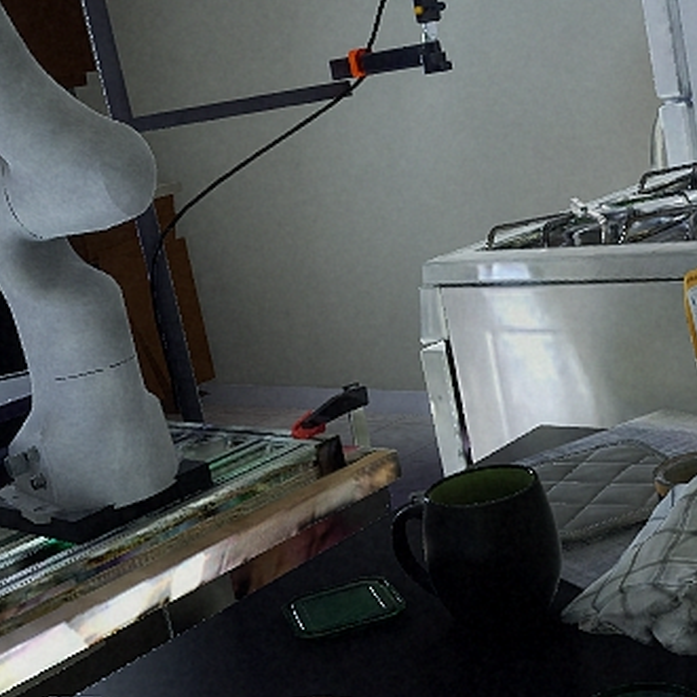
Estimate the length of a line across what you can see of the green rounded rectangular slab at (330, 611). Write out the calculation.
Physical size ~ 9.2 cm
Endpoints: (289, 623), (396, 593)
Size in the image = sqrt((396 - 289)**2 + (623 - 593)**2) = 111 px
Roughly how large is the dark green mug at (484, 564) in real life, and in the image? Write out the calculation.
Physical size ~ 13.0 cm
Endpoints: (454, 473), (507, 631)
Size in the image = sqrt((507 - 454)**2 + (631 - 473)**2) = 167 px
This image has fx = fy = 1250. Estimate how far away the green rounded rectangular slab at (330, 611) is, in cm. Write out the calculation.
Depth = focal length * physical size / size in the image = 1250 * 9.2 / 111 = 103.6 cm
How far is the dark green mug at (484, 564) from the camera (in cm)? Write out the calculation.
Depth = focal length * physical size / size in the image = 1250 * 13.0 / 167 = 97.3 cm
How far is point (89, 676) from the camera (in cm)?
120.4
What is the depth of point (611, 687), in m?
0.84
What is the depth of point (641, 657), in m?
0.87
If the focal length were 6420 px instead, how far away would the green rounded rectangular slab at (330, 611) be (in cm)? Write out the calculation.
Depth = focal length * physical size / size in the image = 6420 * 9.2 / 111 = 532.1 cm
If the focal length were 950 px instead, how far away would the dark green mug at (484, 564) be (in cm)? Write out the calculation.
Depth = focal length * physical size / size in the image = 950 * 13.0 / 167 = 74.0 cm
